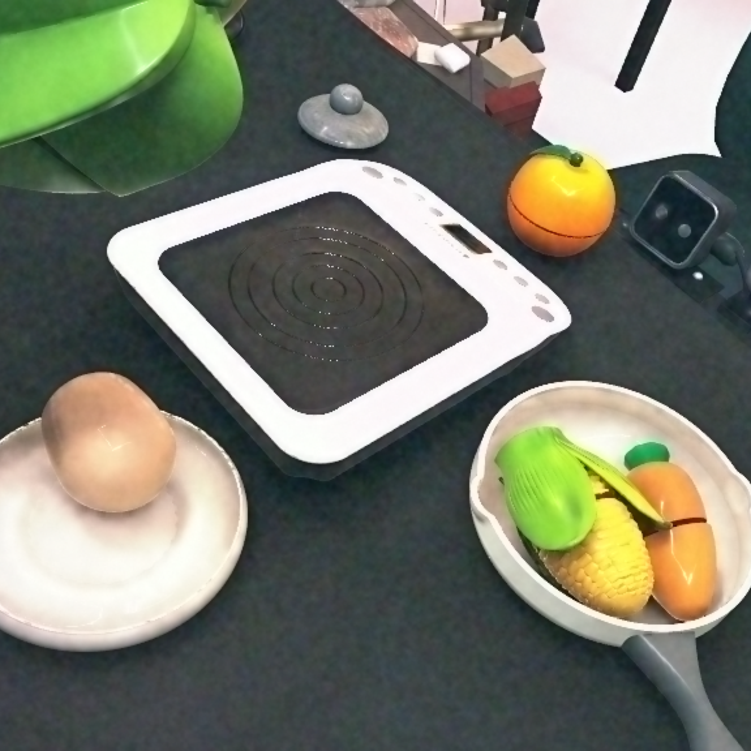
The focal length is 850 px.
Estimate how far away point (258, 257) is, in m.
0.389
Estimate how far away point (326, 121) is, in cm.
51.6
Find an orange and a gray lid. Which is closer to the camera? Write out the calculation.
Orange: pixel (588, 193), depth ≈ 45.5 cm
Gray lid: pixel (348, 116), depth ≈ 52.0 cm
Comparison: 45.5 < 52.0
Answer: orange
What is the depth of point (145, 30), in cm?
10.1
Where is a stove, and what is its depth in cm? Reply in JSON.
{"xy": [299, 323], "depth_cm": 36.6}
